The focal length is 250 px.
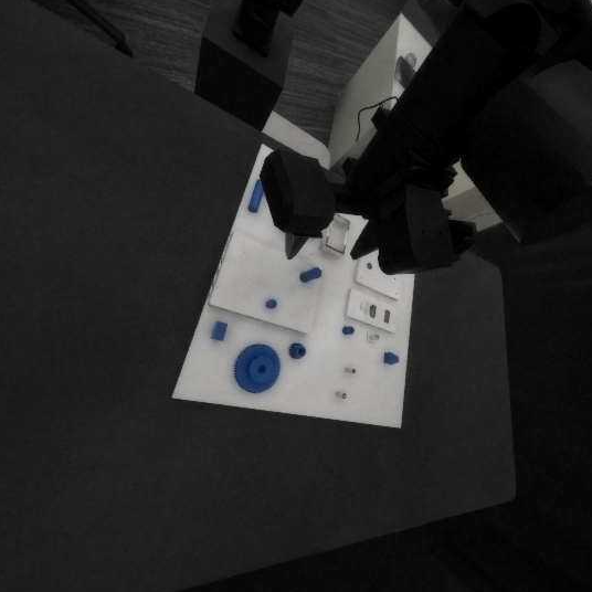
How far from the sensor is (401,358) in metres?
0.473

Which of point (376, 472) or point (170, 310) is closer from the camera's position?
point (170, 310)

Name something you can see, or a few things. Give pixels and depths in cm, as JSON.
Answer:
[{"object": "large blue gear", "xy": [250, 366], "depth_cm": 32.0}]

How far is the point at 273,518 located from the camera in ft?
1.102

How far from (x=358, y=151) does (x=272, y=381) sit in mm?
1242

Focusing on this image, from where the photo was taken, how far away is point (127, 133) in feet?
1.030

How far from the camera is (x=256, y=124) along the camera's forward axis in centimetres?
52.1

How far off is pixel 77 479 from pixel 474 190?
1923 mm

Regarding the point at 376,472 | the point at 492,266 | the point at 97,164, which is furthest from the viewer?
the point at 492,266

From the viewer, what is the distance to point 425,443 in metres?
0.481

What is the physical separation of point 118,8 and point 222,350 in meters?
1.594

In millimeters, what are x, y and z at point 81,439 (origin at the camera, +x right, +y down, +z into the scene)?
(-210, 140, 263)

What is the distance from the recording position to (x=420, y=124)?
14.3cm

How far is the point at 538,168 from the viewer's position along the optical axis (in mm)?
96

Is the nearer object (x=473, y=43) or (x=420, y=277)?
(x=473, y=43)

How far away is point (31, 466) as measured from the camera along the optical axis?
9.68 inches

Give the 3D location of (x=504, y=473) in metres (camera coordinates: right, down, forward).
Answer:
(0.502, 0.421, 0.589)

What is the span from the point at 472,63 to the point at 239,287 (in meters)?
0.290
